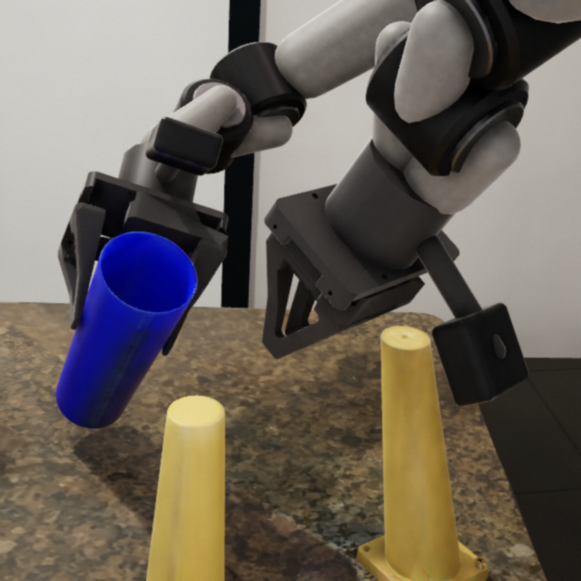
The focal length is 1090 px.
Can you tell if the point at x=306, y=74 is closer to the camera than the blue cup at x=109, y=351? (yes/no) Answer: No
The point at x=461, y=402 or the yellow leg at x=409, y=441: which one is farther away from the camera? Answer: yellow leg at x=409, y=441
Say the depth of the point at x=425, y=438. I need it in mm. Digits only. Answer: 652
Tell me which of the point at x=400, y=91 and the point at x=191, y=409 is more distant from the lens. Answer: point at x=191, y=409
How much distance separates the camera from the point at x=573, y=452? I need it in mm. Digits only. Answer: 2377
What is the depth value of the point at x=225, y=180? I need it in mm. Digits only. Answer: 2442
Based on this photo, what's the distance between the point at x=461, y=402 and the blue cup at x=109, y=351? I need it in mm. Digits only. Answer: 265
